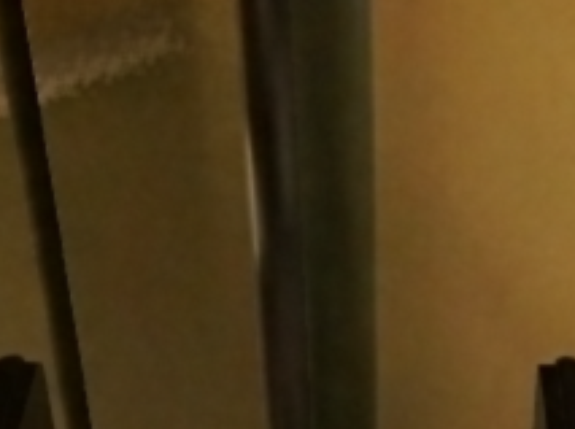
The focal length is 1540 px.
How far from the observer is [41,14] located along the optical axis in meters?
0.239

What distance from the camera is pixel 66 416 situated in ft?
0.993

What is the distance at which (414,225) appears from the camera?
174mm

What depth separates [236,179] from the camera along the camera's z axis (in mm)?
206

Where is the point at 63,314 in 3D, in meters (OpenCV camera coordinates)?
(-0.041, 0.019, 0.290)

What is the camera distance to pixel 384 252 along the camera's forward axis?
7.16 inches

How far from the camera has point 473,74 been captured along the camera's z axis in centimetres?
15.5

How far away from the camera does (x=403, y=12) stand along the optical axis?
6.35 inches

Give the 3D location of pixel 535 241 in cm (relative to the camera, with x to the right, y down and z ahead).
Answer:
(2.5, 0.3, 15.7)

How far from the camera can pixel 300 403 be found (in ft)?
0.482

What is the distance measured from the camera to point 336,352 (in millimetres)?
143
